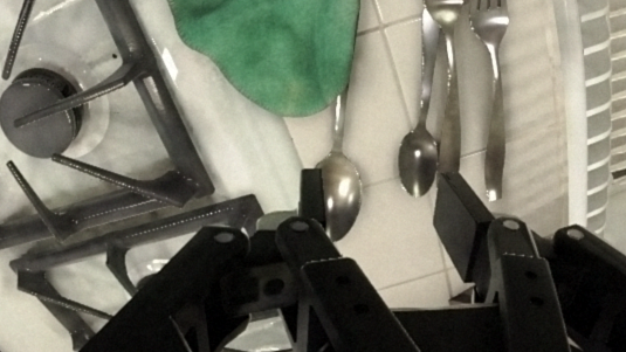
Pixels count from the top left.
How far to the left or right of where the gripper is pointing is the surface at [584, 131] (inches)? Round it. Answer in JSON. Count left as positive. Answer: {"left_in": -4}
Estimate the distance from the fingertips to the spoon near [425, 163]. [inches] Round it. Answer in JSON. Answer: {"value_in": 7}
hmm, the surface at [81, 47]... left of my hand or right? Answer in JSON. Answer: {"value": "left"}
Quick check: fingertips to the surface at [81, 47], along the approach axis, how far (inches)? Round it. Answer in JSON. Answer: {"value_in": 7}
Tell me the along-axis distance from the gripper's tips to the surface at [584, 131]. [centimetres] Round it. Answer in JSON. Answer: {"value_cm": 4}
